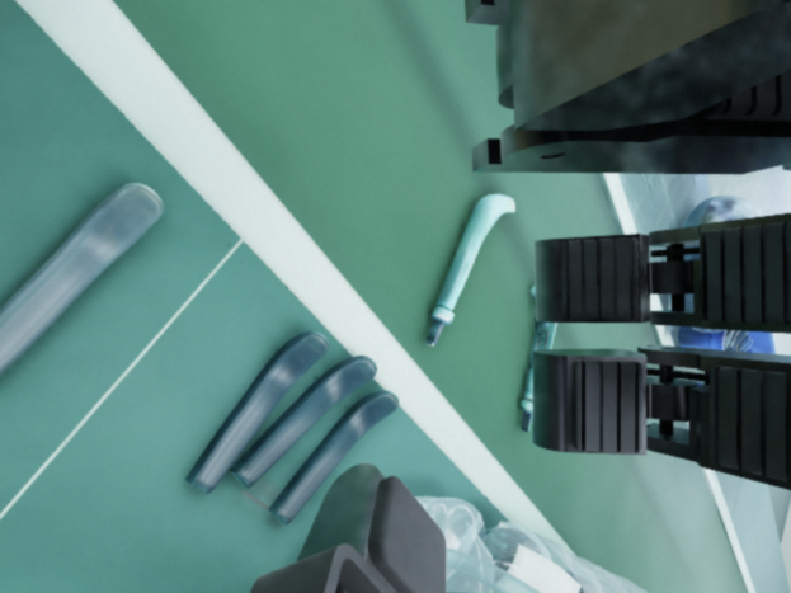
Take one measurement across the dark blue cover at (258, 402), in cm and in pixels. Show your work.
Actual size ≈ 12.6 cm
Edge pixels: (192, 484), (316, 332)
Apparent size = √((316 − 192)² + (484 − 332)²) = 196 px
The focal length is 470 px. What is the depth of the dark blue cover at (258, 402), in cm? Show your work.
Depth = focal length × actual size ÷ apparent size = 470 × 12.6 ÷ 196 = 30.2 cm
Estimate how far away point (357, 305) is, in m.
0.384
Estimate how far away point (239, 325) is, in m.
0.320
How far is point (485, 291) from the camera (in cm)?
50.8
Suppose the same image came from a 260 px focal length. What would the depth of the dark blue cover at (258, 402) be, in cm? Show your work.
Depth = focal length × actual size ÷ apparent size = 260 × 12.6 ÷ 196 = 16.7 cm
